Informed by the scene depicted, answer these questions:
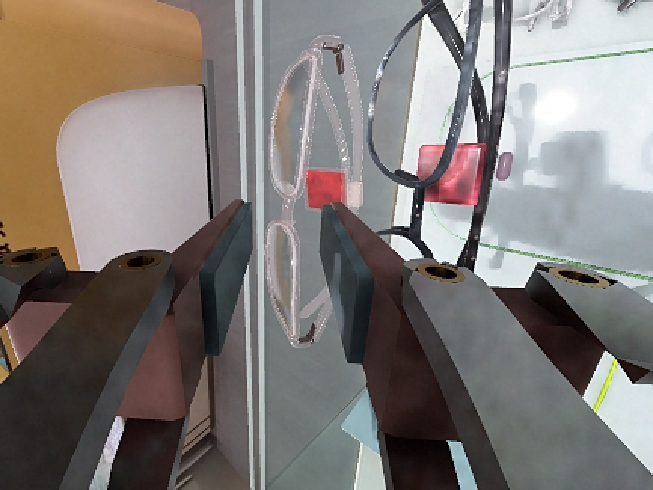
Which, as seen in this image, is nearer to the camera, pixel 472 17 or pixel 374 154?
pixel 472 17

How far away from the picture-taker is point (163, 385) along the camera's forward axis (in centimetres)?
4.2

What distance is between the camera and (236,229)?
0.074 metres

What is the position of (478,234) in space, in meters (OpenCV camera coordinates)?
(0.051, -0.004, 0.118)

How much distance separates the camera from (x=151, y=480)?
0.038 metres

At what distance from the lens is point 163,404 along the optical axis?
43 mm

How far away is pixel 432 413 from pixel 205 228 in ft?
0.196

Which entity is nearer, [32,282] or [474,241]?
[32,282]

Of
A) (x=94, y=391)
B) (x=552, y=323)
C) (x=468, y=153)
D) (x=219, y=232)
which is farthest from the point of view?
(x=468, y=153)

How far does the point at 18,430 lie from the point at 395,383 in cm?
4.4

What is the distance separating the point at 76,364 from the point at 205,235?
0.155 ft

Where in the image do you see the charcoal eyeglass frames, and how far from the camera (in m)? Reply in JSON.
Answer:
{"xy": [418, 71], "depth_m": 0.100}

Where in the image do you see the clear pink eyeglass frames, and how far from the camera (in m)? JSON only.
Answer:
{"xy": [279, 257], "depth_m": 0.143}

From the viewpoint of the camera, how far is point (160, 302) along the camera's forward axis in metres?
0.034

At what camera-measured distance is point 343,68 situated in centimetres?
11.6

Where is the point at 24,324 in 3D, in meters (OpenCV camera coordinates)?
(-0.045, 0.012, 0.035)

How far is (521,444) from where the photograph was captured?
2.2 cm

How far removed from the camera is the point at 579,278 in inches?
2.00
